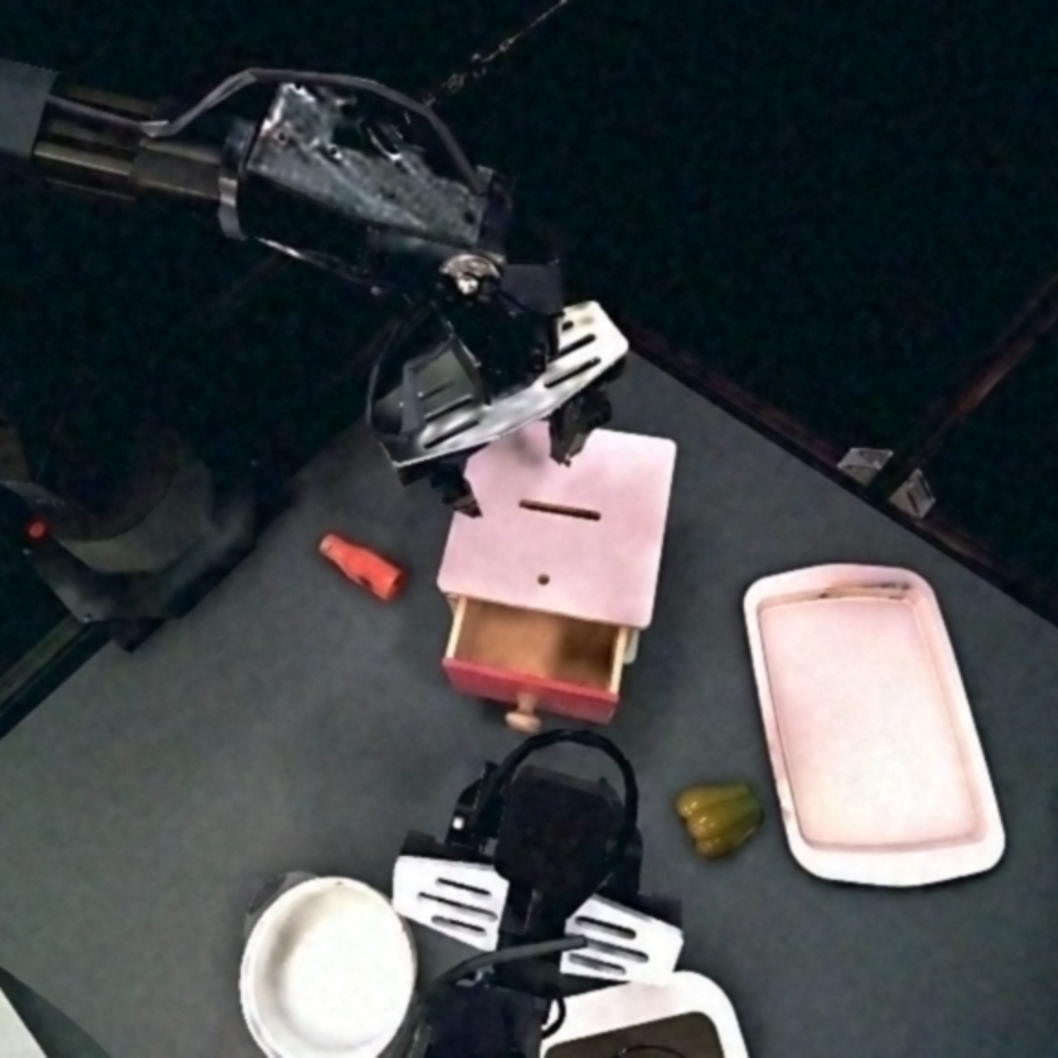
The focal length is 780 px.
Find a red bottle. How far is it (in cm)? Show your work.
Position in the image: (351, 555)
Edge pixels: (322, 541), (400, 589)
Apparent size = √((400 - 322)² + (589 - 541)²) = 92 px
Physical size ≈ 7.8 cm
Depth = focal length · physical size / apparent size = 780 · 7.8 / 92 = 66.1 cm
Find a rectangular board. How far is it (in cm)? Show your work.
Position in the image: (875, 763)
Edge pixels: (835, 564), (906, 884)
Apparent size = √((906 - 835)² + (884 - 564)²) = 328 px
Physical size ≈ 23.4 cm
Depth = focal length · physical size / apparent size = 780 · 23.4 / 328 = 55.6 cm
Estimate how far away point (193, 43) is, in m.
0.614
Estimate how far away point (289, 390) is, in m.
0.762
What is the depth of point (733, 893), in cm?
55.7
